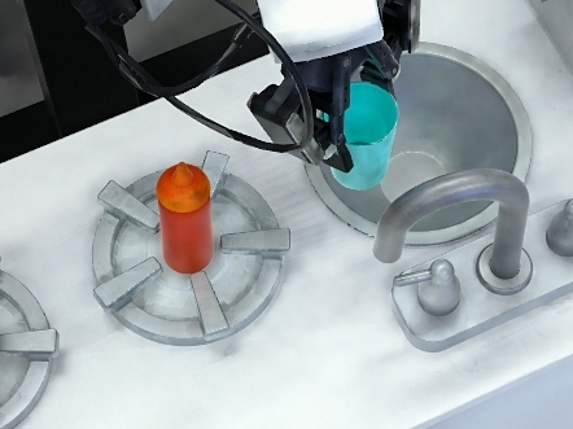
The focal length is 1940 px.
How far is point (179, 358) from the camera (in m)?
1.297
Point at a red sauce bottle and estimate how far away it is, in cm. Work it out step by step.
Position in the image: (183, 240)
Edge pixels: (160, 237), (212, 233)
Span in pixels = √((212 - 160)² + (237 - 233)²) = 52 px
Physical span ≈ 3.4 cm
Distance = focal length · physical span / span in pixels = 1940 · 3.4 / 52 = 126.8 cm
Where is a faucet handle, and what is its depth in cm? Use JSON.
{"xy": [437, 292], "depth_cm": 127.2}
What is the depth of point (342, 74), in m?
1.171
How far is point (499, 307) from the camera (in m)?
1.300
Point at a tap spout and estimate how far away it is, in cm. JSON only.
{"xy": [484, 183], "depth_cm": 118.0}
